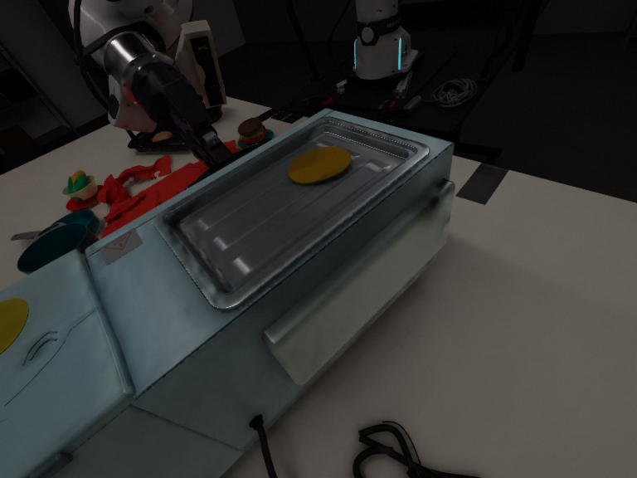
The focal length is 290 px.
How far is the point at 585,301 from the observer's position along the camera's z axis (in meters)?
0.351

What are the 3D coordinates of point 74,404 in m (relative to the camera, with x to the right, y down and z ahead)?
(-0.135, 0.091, 0.162)

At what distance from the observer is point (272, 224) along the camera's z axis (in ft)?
0.834

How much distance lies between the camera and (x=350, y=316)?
26.7 centimetres

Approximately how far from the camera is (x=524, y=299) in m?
0.367

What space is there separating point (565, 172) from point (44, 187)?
90.20 inches

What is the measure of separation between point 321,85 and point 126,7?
77.1 cm

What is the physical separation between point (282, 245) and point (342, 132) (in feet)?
0.560

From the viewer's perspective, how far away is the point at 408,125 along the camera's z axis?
760mm

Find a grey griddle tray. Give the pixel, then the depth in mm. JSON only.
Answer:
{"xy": [228, 247], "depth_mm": 245}

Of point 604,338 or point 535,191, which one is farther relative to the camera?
point 535,191

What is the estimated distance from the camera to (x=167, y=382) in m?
0.175

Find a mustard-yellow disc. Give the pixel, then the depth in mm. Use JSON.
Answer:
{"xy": [322, 162], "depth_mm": 297}

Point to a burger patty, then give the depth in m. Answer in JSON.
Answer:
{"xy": [245, 126], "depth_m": 0.774}

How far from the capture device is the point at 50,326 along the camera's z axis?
206 millimetres

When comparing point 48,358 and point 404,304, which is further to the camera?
point 404,304

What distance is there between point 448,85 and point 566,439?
845 mm

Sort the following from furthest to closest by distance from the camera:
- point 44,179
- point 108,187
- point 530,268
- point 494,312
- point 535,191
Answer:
point 44,179 → point 108,187 → point 535,191 → point 530,268 → point 494,312

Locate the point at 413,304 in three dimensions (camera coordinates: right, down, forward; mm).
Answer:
(127, 87, 391)

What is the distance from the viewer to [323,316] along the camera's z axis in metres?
0.234

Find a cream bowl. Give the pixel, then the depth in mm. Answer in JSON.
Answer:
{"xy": [89, 191], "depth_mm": 736}

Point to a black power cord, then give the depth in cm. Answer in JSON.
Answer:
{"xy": [416, 468], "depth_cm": 26.8}
